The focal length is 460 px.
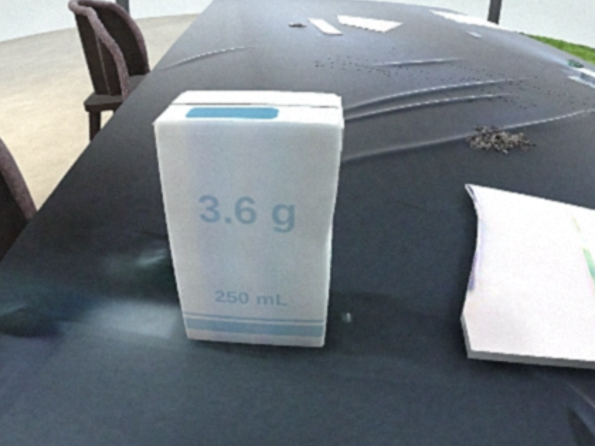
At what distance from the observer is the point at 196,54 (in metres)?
0.764

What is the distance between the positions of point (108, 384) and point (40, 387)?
0.034 m

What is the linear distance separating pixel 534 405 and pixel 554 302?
2.68 inches

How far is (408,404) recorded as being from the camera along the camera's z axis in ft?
0.580

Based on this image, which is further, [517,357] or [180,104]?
[517,357]

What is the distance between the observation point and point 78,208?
30.6 centimetres

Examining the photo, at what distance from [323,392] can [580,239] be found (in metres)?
0.217

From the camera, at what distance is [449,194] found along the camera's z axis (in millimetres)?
336

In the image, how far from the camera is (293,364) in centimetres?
19.5

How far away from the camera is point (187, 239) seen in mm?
173

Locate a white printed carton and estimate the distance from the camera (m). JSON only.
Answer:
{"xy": [274, 235], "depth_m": 0.169}

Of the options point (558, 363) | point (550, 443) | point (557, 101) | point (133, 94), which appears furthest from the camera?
point (557, 101)

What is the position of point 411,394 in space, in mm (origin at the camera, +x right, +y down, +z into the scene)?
(49, 73, 181)

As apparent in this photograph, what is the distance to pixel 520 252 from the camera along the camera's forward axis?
0.257 m

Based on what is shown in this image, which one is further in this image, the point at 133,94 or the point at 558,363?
the point at 133,94

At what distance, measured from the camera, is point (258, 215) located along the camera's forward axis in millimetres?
165

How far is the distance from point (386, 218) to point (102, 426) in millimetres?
215

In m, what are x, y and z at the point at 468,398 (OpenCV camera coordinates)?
(0.074, 0.075, 0.178)
